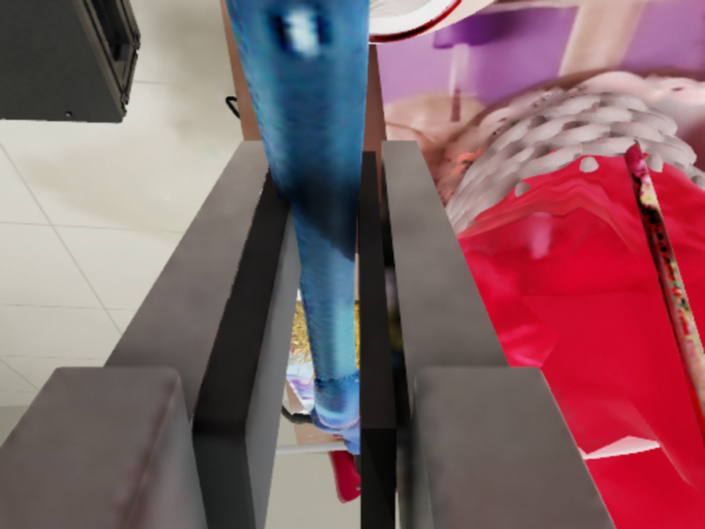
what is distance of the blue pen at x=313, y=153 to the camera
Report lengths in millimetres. About 55 mm.
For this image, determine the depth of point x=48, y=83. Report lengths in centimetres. About 71.1 cm.
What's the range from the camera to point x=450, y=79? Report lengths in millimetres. About 229 mm.
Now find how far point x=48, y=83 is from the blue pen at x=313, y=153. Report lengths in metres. About 0.759 m.
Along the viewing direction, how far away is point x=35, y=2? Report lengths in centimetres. About 61.1 cm.
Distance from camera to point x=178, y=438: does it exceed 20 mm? Yes.
